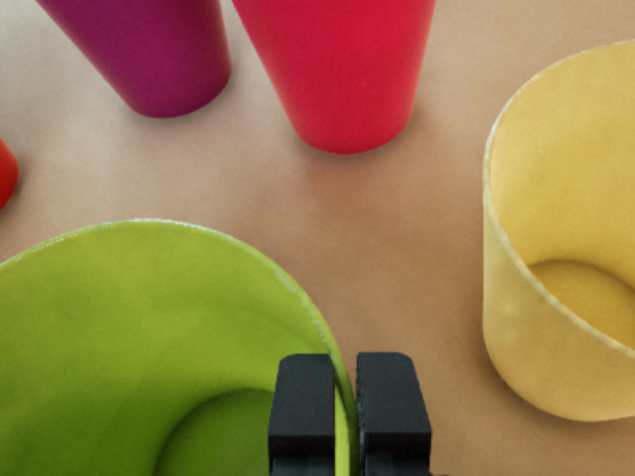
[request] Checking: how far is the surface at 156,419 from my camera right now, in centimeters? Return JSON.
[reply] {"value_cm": 14.0}
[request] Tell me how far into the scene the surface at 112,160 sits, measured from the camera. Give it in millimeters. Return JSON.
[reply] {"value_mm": 225}
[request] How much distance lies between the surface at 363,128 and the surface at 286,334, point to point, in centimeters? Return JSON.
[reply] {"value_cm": 11.2}
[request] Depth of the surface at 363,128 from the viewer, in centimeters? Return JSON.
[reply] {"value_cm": 19.1}
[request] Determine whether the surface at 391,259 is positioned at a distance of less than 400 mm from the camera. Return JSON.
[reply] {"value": true}
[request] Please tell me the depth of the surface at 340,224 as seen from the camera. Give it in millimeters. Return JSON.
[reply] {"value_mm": 192}
